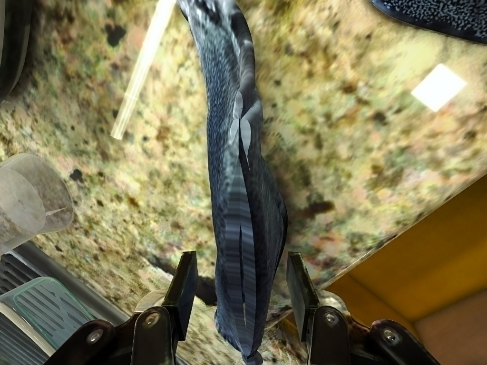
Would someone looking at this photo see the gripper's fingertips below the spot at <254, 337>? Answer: no
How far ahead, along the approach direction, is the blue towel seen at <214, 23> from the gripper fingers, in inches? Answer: ~0.8in
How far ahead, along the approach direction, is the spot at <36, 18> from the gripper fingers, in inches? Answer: ~3.6in
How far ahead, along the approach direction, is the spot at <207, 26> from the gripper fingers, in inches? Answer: ~0.9in
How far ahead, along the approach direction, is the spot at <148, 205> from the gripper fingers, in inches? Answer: ~2.9in
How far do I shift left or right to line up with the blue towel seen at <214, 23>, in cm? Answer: 1.4cm to the left
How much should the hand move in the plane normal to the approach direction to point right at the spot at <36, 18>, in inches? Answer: 6.4in to the left; 6.1in up
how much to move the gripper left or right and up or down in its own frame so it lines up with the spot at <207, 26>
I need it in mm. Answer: 18mm to the left; 128mm up
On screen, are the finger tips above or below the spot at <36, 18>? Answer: below
